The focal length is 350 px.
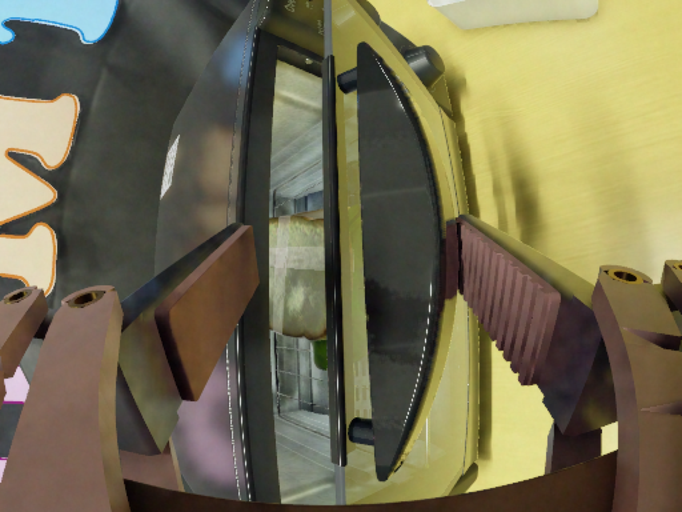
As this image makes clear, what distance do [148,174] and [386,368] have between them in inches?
24.61

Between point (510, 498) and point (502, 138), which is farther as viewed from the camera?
point (502, 138)

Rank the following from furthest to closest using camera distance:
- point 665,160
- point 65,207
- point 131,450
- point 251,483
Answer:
point 65,207 > point 665,160 > point 251,483 > point 131,450

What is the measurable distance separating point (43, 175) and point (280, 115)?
19.20 inches

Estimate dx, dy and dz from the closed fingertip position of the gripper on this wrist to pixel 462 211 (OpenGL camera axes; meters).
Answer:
(0.087, 0.030, -0.135)

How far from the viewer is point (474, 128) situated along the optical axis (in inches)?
10.95

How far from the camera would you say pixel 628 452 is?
1.6cm

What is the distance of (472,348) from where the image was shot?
0.227 meters

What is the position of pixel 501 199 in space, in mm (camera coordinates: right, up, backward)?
(130, 46, -257)

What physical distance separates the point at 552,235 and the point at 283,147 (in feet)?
0.747

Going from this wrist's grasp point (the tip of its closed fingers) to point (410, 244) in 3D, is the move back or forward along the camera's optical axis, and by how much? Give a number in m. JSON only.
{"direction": "back", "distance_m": 0.024}

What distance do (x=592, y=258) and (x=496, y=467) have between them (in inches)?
7.22

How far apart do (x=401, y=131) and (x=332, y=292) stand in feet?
0.165

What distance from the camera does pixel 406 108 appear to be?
93 mm

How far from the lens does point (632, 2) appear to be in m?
0.152

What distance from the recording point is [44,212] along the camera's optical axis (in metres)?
0.415

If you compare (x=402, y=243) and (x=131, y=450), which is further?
(x=402, y=243)

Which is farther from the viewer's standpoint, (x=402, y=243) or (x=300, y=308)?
(x=300, y=308)

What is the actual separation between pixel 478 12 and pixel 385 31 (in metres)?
0.103

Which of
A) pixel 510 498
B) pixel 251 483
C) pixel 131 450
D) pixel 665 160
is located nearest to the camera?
pixel 510 498

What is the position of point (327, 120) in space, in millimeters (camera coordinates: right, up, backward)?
(-5, 45, -110)

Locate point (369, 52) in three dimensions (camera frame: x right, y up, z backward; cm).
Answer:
(1.0, 7.1, -10.6)

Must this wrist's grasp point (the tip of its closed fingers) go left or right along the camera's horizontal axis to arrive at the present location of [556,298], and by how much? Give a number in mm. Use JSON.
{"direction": "right", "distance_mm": 32}

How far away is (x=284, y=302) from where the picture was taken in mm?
279

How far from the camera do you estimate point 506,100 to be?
253 mm

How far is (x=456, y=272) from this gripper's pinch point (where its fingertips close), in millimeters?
35

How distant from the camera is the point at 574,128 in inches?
8.16
